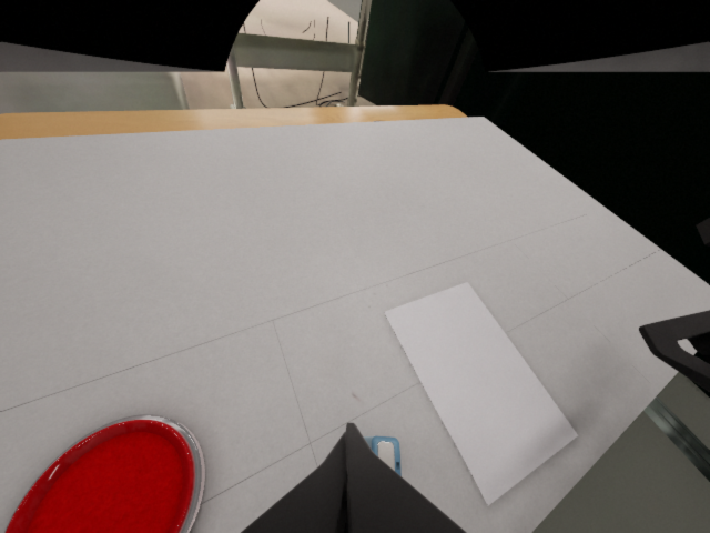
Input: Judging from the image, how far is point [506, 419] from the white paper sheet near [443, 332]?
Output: 77mm.
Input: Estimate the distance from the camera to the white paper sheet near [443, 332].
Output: 229mm.
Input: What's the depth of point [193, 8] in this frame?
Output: 12mm.
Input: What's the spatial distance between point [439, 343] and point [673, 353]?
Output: 131mm.
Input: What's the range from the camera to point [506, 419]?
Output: 195mm.
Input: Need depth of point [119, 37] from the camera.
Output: 13mm.
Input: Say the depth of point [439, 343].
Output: 222mm.
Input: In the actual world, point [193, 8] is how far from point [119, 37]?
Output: 4mm.
